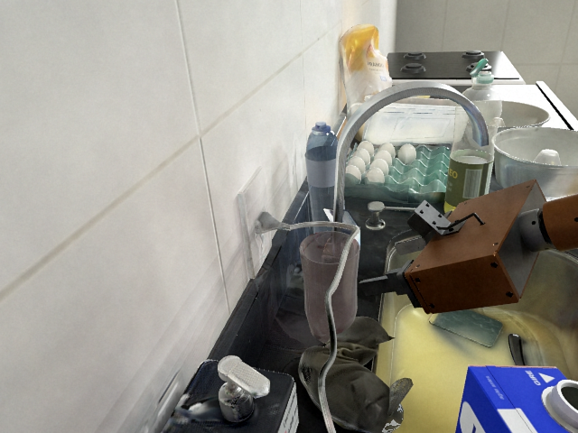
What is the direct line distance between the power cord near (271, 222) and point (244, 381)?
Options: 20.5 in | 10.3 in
10.3 in
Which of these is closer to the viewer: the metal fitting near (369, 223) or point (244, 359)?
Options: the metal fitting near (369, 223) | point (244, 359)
point (244, 359)
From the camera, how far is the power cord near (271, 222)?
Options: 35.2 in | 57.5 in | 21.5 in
21.5 in
